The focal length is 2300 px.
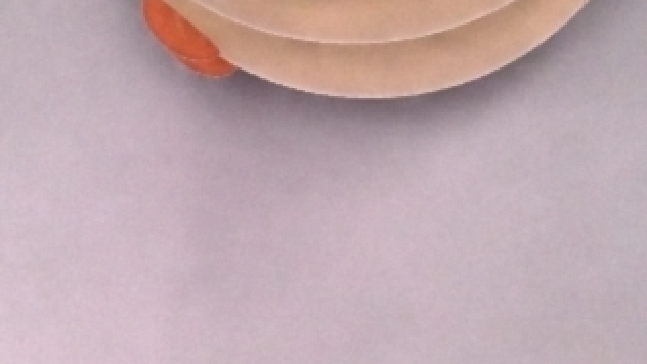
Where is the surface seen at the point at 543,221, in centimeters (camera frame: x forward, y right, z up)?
(41.8, 4.0, -0.7)

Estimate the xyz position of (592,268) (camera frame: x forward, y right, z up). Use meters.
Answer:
(0.415, 0.048, -0.016)

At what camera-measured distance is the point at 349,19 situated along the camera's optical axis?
1.213 ft

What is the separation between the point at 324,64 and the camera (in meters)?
0.40

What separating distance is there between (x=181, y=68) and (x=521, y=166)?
0.07 meters

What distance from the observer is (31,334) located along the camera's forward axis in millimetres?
420

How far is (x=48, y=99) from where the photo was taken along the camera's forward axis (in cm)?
43.1

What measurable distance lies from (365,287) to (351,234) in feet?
0.03

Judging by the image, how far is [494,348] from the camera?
412 millimetres

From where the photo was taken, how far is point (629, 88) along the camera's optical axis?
1.387ft

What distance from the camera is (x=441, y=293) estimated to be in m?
0.42

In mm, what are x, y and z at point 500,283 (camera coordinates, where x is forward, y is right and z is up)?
(415, 32, -18)

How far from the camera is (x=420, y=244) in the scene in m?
0.42

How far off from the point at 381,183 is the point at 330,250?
1.6 cm

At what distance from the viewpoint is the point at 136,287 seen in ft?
1.38
